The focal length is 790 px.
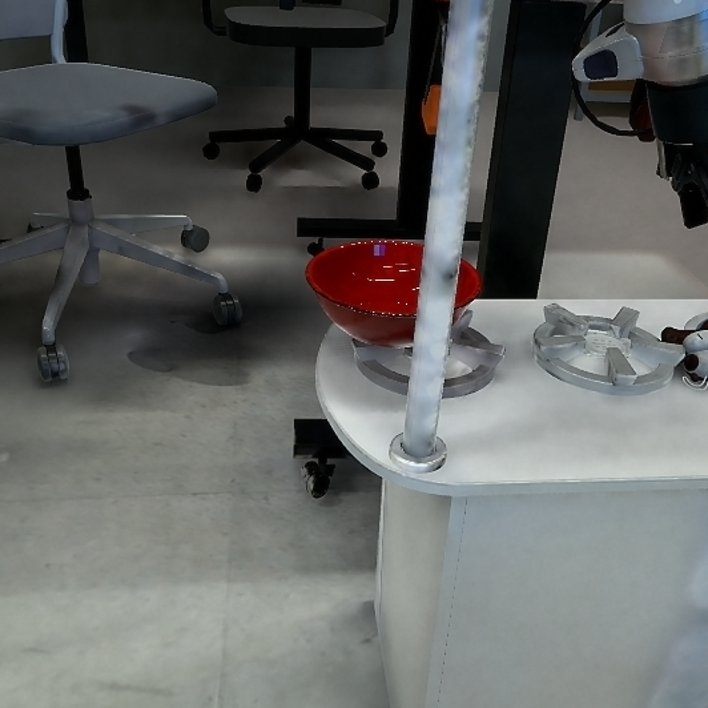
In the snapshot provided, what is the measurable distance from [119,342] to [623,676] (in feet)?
3.83

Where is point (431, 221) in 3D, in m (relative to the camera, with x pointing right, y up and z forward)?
(0.050, 0.086, 0.505)

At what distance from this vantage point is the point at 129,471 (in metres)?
1.25

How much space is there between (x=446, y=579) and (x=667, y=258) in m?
1.69

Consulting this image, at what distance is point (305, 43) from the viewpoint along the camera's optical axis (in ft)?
7.31

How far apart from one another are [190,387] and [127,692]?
63.3cm

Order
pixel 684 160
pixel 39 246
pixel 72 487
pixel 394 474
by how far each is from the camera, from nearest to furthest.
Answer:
1. pixel 394 474
2. pixel 684 160
3. pixel 72 487
4. pixel 39 246

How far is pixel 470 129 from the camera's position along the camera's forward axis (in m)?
0.47

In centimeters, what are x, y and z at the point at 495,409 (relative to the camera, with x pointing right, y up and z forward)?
(12.0, -4.6, 67.0)

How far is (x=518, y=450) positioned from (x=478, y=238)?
1455 mm

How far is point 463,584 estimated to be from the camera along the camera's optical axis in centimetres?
64.5

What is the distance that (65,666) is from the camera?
94.7 cm

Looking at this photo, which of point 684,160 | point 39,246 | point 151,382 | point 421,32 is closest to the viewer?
point 684,160

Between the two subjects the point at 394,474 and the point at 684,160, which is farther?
the point at 684,160

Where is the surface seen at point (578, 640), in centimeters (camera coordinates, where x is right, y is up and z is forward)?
(19.3, -24.7, 69.4)

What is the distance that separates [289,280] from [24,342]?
0.61m

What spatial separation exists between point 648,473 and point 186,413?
943mm

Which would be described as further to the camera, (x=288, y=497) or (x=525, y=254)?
(x=288, y=497)

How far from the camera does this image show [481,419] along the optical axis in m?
0.66

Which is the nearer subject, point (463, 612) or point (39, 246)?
point (463, 612)

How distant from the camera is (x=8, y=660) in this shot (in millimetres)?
950

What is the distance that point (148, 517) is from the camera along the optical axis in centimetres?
116.7

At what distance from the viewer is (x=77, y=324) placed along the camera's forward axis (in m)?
1.65
